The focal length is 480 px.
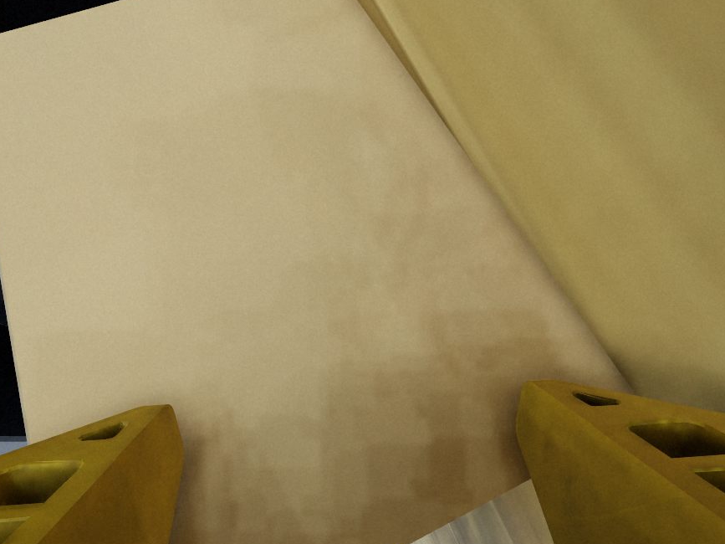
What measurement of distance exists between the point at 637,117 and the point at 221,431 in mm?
102

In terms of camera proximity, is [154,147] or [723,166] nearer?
[723,166]

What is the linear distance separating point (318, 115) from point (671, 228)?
3.87 inches

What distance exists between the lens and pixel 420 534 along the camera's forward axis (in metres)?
0.099

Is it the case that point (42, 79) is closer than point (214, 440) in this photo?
No

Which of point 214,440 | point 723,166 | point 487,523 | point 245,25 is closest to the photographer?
point 723,166

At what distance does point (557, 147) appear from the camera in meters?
0.107

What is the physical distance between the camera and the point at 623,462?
64 mm

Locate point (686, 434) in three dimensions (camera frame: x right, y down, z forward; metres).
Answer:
(0.047, 0.024, 0.072)

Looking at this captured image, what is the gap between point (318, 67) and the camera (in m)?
0.156

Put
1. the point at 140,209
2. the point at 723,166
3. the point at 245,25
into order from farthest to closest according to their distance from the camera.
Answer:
the point at 245,25, the point at 140,209, the point at 723,166

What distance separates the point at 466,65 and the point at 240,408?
102 millimetres

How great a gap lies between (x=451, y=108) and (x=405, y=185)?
0.087 feet

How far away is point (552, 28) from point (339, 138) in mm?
65

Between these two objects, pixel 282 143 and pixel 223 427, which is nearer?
pixel 223 427

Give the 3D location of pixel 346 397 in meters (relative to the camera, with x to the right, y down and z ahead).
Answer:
(-0.004, 0.029, 0.110)

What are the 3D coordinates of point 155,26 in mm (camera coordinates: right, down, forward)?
(-70, -83, 161)

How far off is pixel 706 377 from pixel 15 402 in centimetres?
190.8

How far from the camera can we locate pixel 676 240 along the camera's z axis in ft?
0.290

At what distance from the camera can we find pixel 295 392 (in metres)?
0.110

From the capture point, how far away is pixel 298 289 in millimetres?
121

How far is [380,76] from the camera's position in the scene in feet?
0.508

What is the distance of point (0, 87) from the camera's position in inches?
5.79
